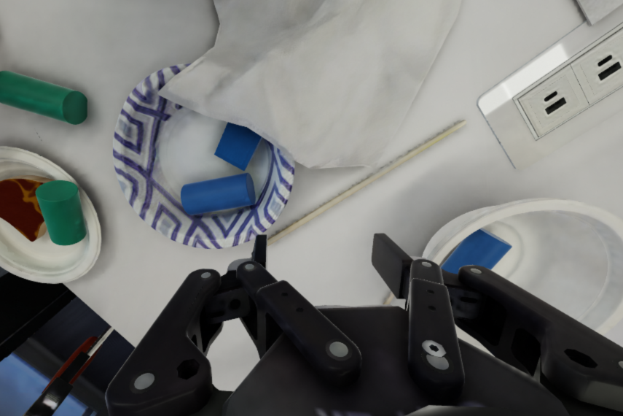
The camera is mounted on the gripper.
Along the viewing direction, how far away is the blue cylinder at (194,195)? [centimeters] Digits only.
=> 22.1
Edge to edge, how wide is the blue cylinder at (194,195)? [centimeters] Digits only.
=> 2.8
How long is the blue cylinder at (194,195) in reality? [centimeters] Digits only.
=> 6.5
